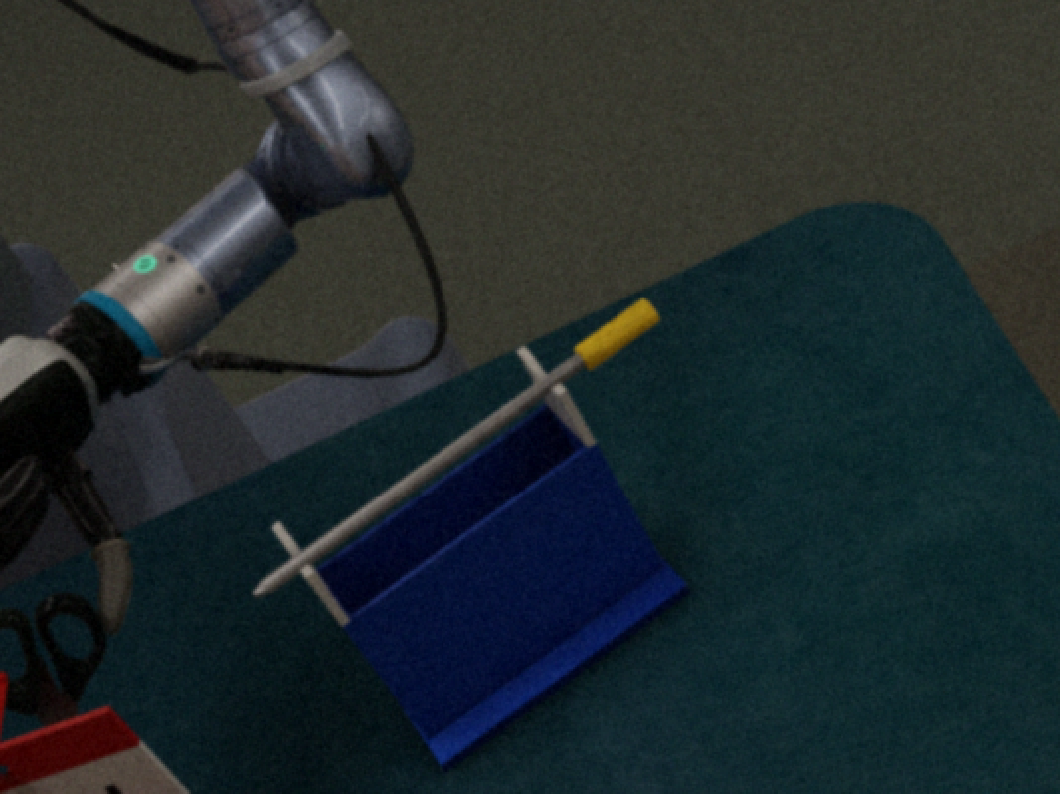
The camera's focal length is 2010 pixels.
Before the grasp: does the blue container at 472,605 fit within a 0.3 m grip aperture? Yes.
